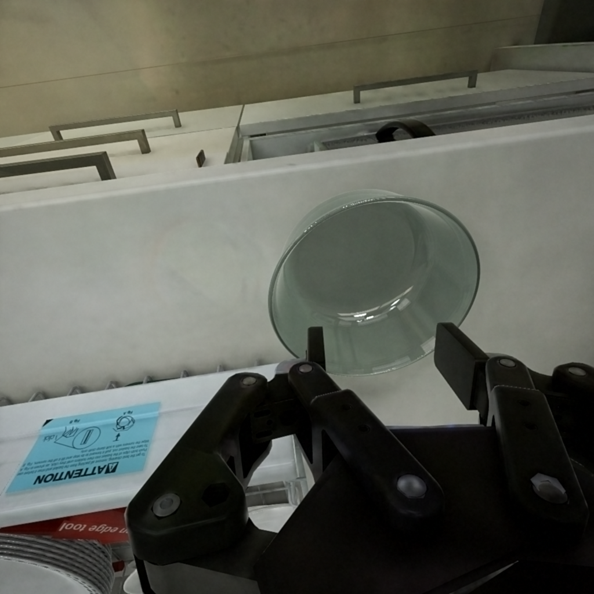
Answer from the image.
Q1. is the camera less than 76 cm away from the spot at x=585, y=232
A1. yes

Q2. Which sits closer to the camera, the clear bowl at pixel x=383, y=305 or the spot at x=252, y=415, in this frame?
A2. spot at x=252, y=415

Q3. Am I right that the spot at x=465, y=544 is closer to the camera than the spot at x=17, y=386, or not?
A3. yes

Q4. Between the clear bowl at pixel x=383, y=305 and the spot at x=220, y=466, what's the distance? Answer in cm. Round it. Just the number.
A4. 26

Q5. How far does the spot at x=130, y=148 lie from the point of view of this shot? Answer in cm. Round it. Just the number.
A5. 54

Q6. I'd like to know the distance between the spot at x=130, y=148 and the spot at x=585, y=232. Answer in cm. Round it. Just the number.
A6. 58

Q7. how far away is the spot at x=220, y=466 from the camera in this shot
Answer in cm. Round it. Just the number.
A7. 8

